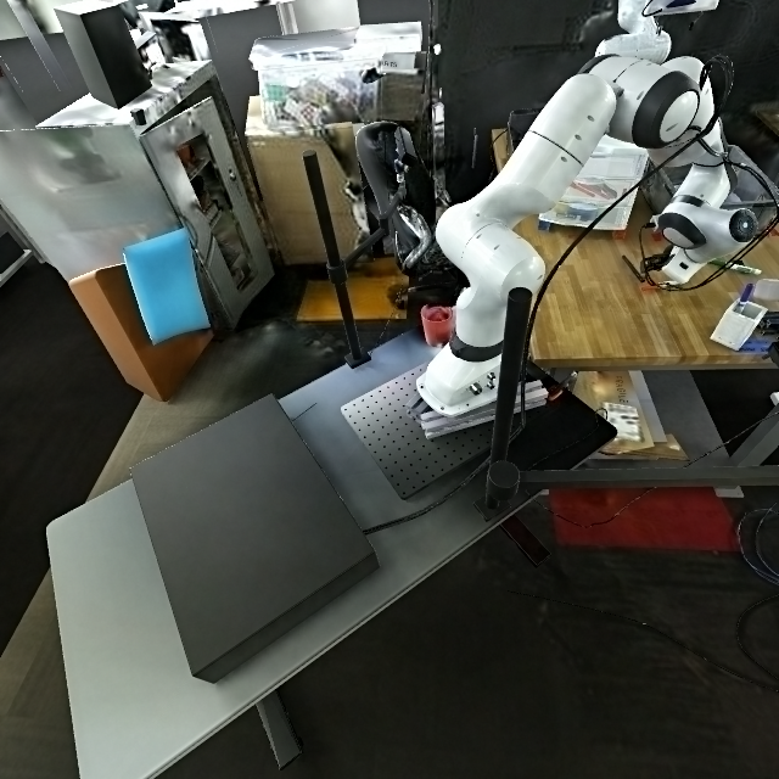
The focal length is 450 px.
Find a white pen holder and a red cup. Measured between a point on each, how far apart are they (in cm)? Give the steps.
White pen holder: at (734, 338), depth ~ 114.2 cm
Red cup: at (442, 324), depth ~ 120.4 cm
Gap across the image ~ 73.0 cm
Depth gap = 120.4 - 114.2 = 6.2 cm
Distance = sqrt(gap across the image**2 + depth gap**2) = sqrt(73.0**2 + 6.2**2) = 73.3 cm
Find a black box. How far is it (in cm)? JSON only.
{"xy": [224, 584], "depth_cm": 82.4}
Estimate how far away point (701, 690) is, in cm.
132.4
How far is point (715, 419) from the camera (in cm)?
189.5
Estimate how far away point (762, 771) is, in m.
1.20
